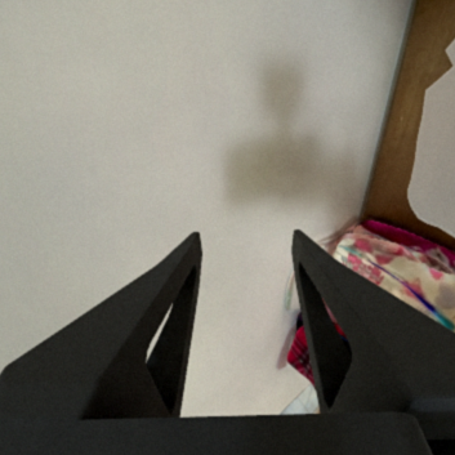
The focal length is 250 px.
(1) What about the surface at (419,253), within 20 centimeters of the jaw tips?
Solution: no
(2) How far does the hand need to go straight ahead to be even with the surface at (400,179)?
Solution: Still 302 millimeters.
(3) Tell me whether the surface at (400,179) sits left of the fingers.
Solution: no
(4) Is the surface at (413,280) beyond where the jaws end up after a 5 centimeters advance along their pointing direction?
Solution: yes
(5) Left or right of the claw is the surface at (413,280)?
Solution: Going by the photo, right.
